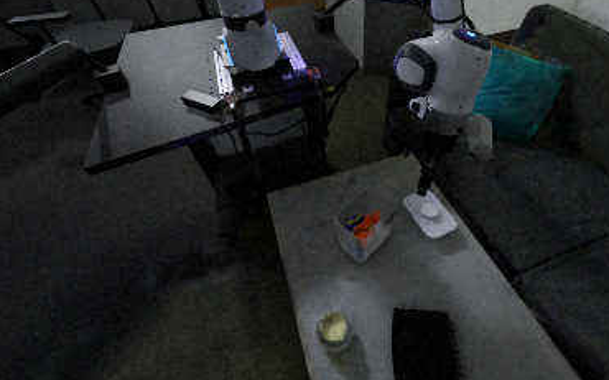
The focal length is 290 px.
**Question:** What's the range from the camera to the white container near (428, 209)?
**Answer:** 815 millimetres from the camera.

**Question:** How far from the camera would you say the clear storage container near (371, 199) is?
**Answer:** I'd estimate 816 millimetres.

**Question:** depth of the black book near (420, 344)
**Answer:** Somewhere near 640 millimetres.

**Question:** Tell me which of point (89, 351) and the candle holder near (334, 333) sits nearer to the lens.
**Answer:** That would be the candle holder near (334, 333).

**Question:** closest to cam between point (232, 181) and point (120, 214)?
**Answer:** Point (232, 181), it seems.

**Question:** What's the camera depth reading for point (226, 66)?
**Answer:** About 832 millimetres from the camera.

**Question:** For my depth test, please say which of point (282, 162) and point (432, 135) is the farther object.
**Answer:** point (282, 162)

